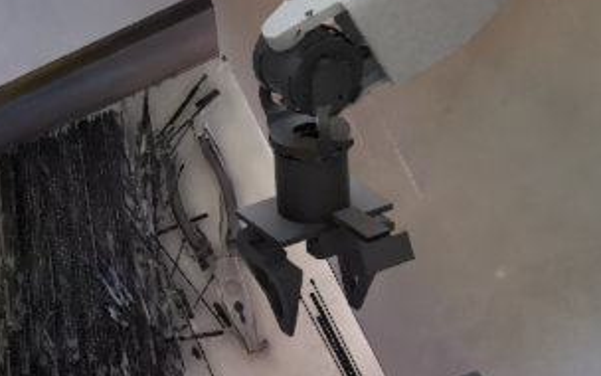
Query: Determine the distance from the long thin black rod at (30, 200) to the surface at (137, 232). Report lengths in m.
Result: It's about 0.1m.
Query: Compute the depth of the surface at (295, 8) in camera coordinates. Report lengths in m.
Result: Roughly 1.9m from the viewpoint.
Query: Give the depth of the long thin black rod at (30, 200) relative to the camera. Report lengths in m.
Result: The depth is 2.1m.
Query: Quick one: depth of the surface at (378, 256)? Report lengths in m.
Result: That's 1.9m.
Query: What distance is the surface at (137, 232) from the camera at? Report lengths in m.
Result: Maybe 2.1m.
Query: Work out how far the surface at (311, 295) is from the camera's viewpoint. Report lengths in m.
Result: 2.0m.
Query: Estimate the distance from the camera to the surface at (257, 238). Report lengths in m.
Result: Close to 2.0m.
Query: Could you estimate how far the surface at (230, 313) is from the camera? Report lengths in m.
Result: Close to 2.1m.
